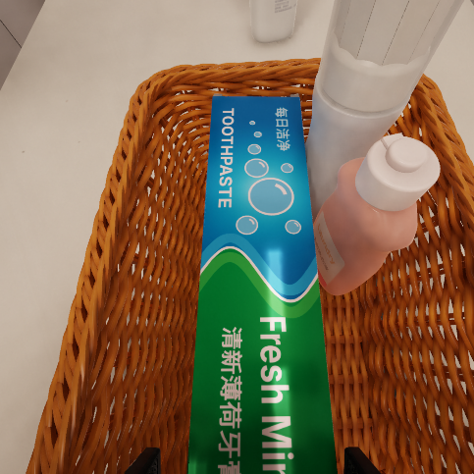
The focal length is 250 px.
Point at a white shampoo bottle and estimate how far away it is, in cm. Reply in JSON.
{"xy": [279, 21], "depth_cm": 30.2}
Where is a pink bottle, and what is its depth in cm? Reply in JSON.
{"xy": [344, 244], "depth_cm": 13.0}
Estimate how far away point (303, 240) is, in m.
0.127
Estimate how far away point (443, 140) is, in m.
0.139
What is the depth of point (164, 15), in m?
0.352
